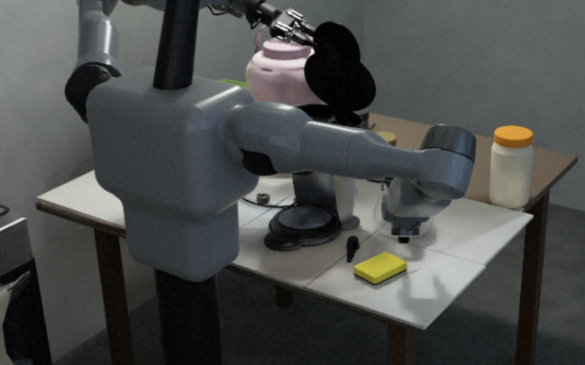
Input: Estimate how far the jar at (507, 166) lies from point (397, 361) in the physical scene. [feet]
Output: My estimate is 2.0 feet.
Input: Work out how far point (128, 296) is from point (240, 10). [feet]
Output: About 5.3 feet.
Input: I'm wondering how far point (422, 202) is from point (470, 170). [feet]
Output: About 0.5 feet apart.
